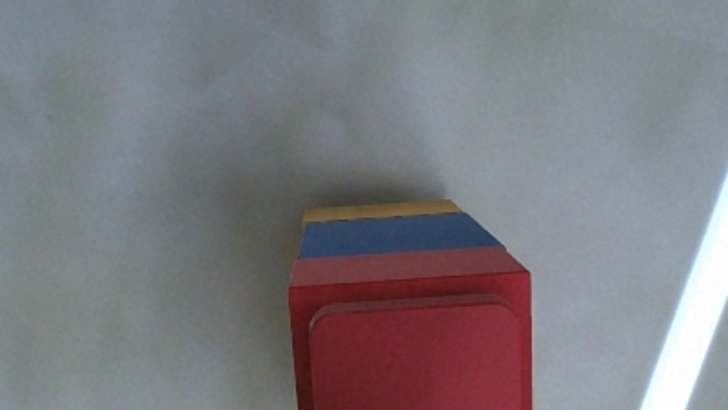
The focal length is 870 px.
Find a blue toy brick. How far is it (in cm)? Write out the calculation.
Position in the image: (445, 227)
Edges: (301, 239), (488, 230)
Size in pixels = √((488 - 301)² + (239 - 230)²) = 187 px
True size ≈ 3.2 cm
Distance = focal length · true size / size in pixels = 870 · 3.2 / 187 = 14.9 cm
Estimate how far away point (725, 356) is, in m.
0.197
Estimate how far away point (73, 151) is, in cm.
18.4
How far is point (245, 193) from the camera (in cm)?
18.7
